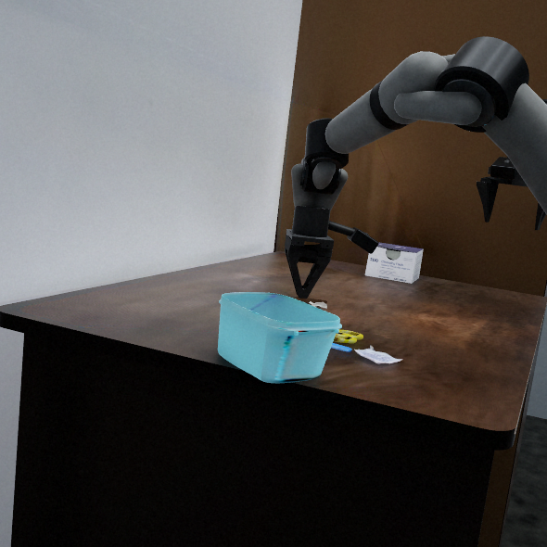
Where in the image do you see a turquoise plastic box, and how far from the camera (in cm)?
(298, 339), 68.4 cm

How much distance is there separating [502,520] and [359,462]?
0.993 metres

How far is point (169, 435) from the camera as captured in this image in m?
0.821

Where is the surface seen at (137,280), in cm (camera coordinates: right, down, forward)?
(-22.3, 1.1, 113.4)

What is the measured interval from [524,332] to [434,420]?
0.497 metres

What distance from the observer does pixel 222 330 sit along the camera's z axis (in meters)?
0.755

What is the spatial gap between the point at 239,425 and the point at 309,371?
0.428 feet

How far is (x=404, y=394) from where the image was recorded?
71.1 cm

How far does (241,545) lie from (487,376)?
0.349m

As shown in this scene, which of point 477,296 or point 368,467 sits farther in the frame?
point 477,296

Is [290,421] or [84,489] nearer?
[290,421]

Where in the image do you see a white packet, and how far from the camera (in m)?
[373, 356], 0.819 m

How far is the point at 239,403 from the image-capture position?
30.88 inches

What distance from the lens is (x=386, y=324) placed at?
102.9cm

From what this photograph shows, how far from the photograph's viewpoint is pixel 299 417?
29.95 inches

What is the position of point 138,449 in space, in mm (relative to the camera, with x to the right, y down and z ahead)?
(-163, 213, 838)

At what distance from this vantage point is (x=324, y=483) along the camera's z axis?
0.760 metres

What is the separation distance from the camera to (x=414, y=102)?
30.71 inches

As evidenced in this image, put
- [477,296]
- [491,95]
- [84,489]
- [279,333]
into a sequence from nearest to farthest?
[279,333] < [491,95] < [84,489] < [477,296]
